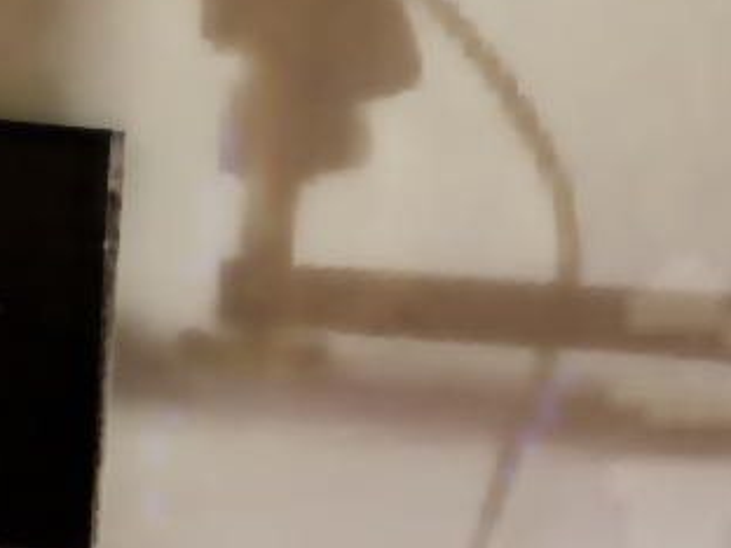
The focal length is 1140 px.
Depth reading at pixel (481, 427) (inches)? 17.4
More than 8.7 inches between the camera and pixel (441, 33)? Yes.
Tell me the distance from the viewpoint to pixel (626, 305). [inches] 15.8
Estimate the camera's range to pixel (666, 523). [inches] 19.4
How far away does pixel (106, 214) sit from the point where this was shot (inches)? 12.6
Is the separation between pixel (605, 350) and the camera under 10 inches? No.
